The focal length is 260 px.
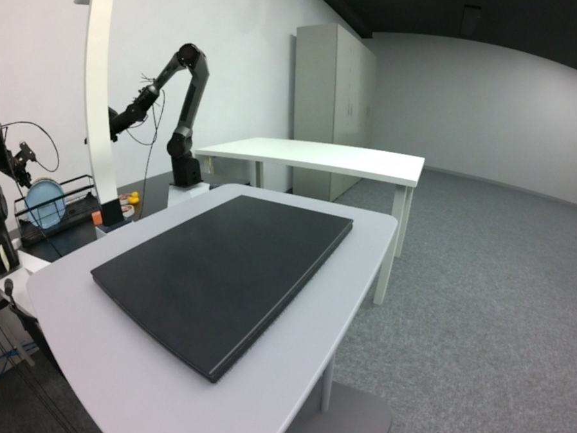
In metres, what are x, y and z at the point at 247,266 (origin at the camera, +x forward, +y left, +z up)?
(0.298, 0.048, -0.057)

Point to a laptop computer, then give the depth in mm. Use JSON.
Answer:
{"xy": [253, 246], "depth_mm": 335}

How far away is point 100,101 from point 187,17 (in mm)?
1353

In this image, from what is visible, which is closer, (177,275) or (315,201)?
(177,275)

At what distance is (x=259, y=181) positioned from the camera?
7.446 ft

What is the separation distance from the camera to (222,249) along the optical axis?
328 mm

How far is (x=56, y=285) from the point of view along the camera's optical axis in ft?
0.845

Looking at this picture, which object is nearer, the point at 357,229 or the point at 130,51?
the point at 357,229

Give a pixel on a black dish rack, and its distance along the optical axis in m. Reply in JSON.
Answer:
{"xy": [77, 217], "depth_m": 0.814}

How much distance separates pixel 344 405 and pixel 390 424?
166 millimetres

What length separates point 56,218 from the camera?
0.754 meters

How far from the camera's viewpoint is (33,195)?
65.0 cm

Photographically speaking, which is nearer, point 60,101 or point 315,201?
point 315,201

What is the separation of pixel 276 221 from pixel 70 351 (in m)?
0.334

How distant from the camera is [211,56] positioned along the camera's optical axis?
5.127 ft

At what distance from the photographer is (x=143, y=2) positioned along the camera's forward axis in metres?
0.966

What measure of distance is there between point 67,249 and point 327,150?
1.478 metres

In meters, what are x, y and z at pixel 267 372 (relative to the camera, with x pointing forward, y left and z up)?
(0.193, 0.019, -0.132)

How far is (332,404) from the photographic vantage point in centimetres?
68.1
